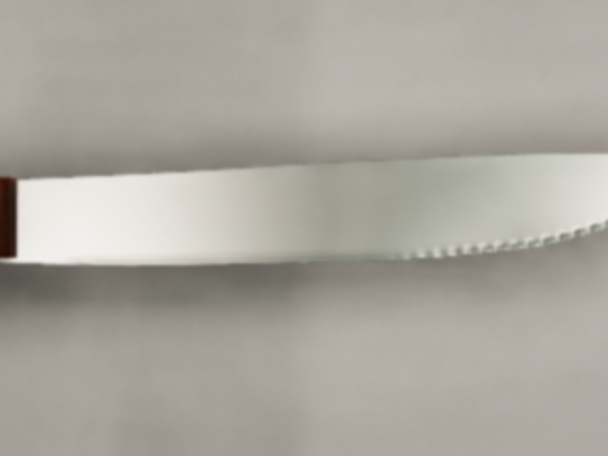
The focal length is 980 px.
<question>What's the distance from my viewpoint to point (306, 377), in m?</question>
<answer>Roughly 0.169 m from the viewpoint.</answer>
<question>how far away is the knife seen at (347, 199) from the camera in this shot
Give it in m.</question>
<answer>Approximately 0.150 m.</answer>
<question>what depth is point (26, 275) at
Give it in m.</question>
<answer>Depth: 0.177 m.</answer>
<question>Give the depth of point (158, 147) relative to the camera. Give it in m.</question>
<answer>Maybe 0.176 m.</answer>
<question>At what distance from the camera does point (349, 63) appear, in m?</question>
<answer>That's 0.173 m.</answer>
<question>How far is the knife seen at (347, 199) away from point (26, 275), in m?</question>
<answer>They're about 0.064 m apart.</answer>
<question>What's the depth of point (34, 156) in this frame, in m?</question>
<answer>0.179 m.</answer>
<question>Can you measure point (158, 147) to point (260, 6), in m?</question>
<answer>Estimated: 0.031 m.</answer>
